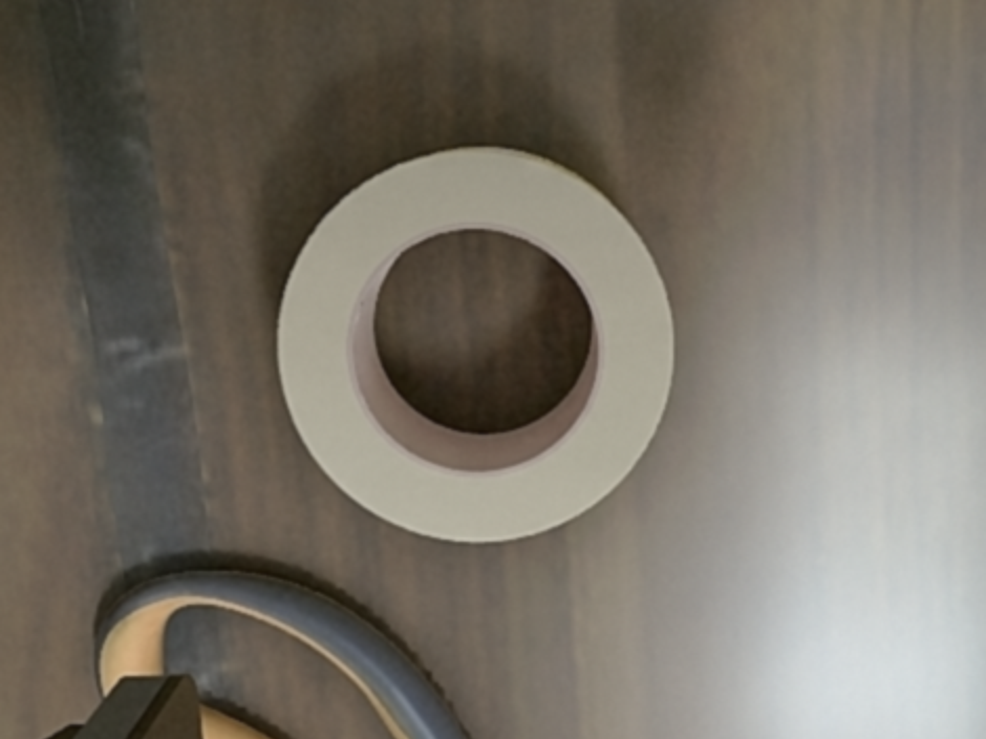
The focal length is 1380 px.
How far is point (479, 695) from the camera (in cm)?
26.1
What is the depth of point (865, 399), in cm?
24.9
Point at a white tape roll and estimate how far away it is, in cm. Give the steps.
Position in the image: (506, 475)
Edge pixels: (276, 344), (673, 344)
Size in pixels = 673 - 276 = 397 px
Actual size ≈ 6.3 cm
Depth = focal length * actual size / size in pixels = 1380 * 6.3 / 397 = 21.9 cm
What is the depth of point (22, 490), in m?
0.253
